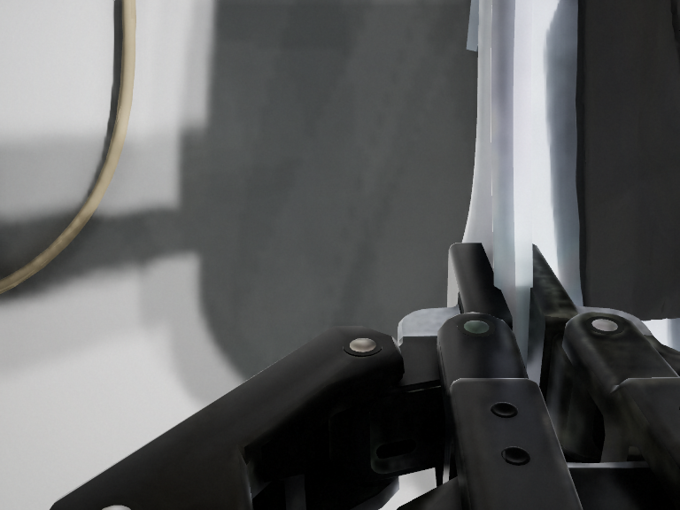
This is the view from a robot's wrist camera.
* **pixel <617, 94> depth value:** 18.4 cm
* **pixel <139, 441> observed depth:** 22.2 cm
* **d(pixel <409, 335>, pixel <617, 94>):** 8.7 cm
